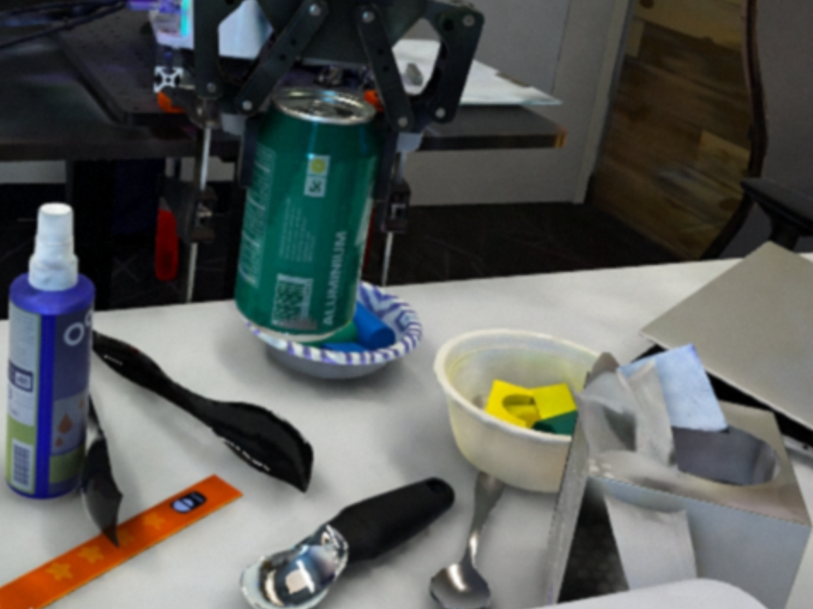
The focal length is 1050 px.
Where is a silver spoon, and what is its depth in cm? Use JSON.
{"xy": [449, 585], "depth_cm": 62.6}
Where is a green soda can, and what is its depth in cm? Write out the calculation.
Location: (305, 190)
Opposite edges: (286, 340), (326, 91)
Apparent span = √((326 − 286)² + (340 − 91)²) = 252 px
Actual span ≈ 13.1 cm
Distance from the camera = focal length × actual span ÷ apparent span = 1050 × 13.1 ÷ 252 = 54.6 cm
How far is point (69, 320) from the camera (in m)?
0.621
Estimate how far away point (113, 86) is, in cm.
100.4
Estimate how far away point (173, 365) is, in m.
0.837
